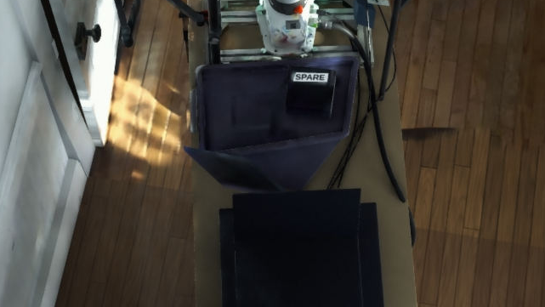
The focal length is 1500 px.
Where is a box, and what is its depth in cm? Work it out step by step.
Position in the image: (302, 99)
Edges: (307, 116), (312, 67)
Span in pixels = √((312 − 307)² + (116 − 67)²) = 49 px
Actual span ≈ 13.9 cm
Depth = focal length × actual span / span in pixels = 1500 × 13.9 / 49 = 425.5 cm
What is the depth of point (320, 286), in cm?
405.4
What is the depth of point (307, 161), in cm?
424.0
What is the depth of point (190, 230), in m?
5.033
